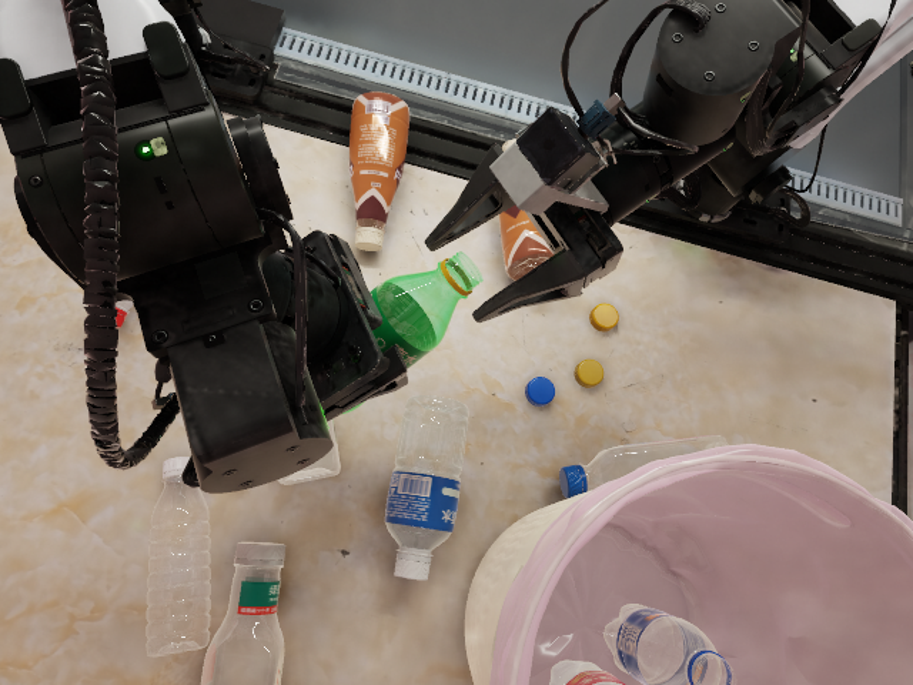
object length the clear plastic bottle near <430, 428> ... 5.6 inches
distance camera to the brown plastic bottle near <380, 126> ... 24.3 inches
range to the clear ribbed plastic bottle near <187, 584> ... 19.4 inches
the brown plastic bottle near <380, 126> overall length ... 5.6 inches
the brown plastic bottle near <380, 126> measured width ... 2.2 inches
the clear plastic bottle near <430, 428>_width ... 2.4 inches
